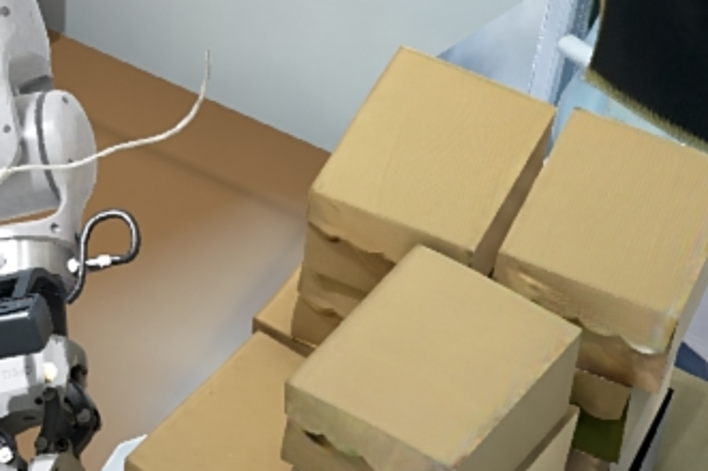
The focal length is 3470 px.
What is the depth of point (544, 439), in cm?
205.6
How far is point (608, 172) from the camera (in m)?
2.112
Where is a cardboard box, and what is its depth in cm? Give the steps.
Position in the image: (638, 217)
Edge pixels: (524, 202), (706, 286)
Span in the image = √((706 − 524)² + (286 − 202)²) = 200 px
True span ≈ 12.2 cm
Depth = focal length × true span ÷ span in the image = 3470 × 12.2 ÷ 200 = 211.7 cm
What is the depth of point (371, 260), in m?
2.094
